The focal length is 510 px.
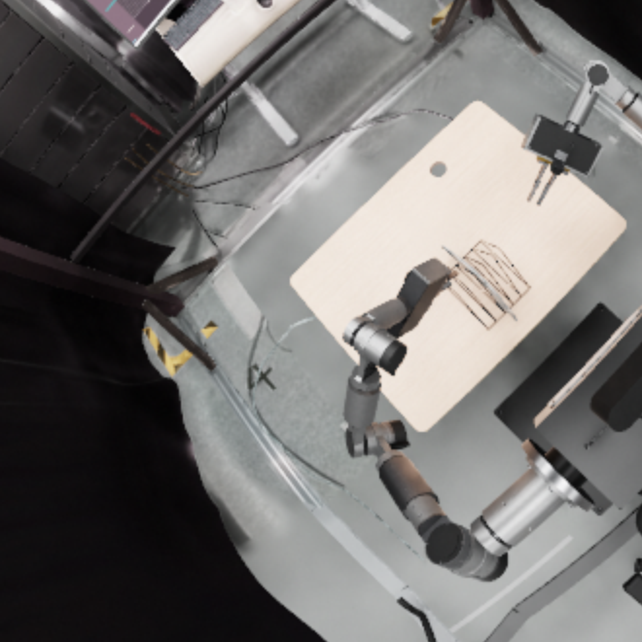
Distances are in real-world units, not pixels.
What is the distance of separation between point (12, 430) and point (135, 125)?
139.8cm

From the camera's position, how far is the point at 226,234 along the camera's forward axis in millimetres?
2449

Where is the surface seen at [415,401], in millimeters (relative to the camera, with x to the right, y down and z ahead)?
(244, 218, 1337)

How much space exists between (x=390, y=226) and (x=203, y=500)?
1.594m

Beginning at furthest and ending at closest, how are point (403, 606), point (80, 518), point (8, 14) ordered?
point (403, 606) → point (80, 518) → point (8, 14)

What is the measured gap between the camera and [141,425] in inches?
89.82

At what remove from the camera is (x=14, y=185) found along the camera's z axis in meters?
1.692

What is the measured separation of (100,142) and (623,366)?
2.238 metres

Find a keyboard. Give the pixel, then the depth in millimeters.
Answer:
[187,30], 1770 millimeters

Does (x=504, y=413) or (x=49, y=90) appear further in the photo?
(x=49, y=90)

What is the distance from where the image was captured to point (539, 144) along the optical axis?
0.934 meters

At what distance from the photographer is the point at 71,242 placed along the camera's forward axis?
80.39 inches

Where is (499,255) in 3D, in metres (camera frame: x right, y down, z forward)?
(0.473, -0.169, 1.296)

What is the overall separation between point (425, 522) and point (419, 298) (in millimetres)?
392

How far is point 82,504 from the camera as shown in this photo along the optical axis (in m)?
1.729

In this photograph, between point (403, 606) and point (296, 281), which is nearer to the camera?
point (296, 281)

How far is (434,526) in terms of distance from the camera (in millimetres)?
767

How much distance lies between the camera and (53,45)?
5.189 ft
